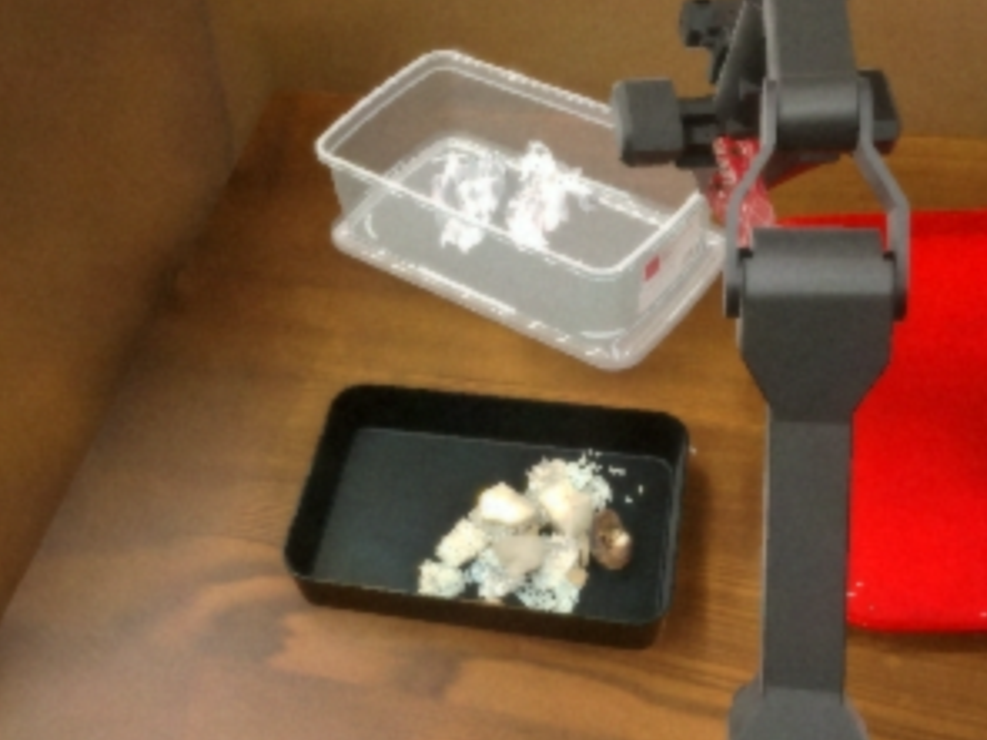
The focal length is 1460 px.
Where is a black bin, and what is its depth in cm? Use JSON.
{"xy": [399, 467], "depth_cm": 112.5}
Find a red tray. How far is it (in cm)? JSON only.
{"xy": [978, 390], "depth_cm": 109.8}
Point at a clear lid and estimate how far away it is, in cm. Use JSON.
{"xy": [707, 276], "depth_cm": 123.6}
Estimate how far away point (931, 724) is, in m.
0.910
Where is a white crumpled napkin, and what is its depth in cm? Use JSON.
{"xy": [543, 209], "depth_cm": 128.7}
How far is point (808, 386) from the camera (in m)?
0.700
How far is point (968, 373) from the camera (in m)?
1.111
